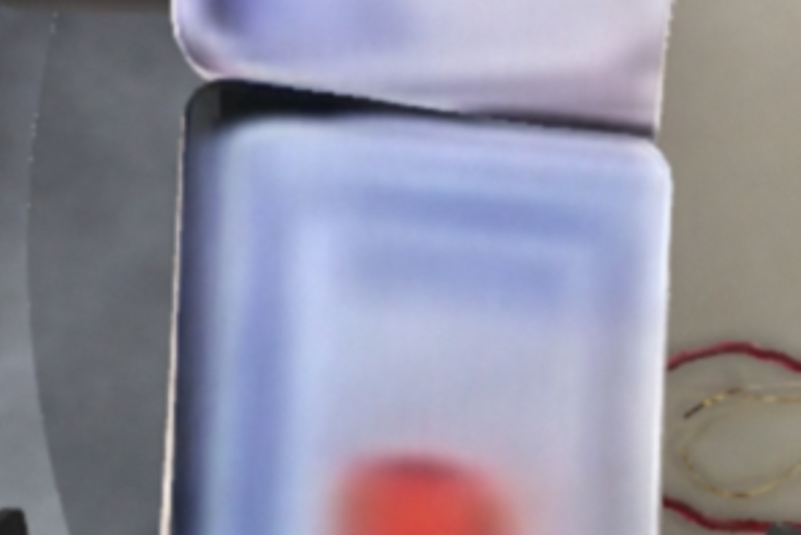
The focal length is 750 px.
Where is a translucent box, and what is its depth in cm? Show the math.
Pixel: (424, 487)
Edge pixels: (171, 506), (659, 524)
Size in the image = √((659 - 171)² + (524 - 506)²) = 488 px
Physical size ≈ 6.5 cm
Distance from the camera = focal length × physical size / size in the image = 750 × 6.5 / 488 = 10.0 cm
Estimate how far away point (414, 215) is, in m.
0.102
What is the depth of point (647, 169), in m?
0.098
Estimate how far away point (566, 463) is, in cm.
9.9
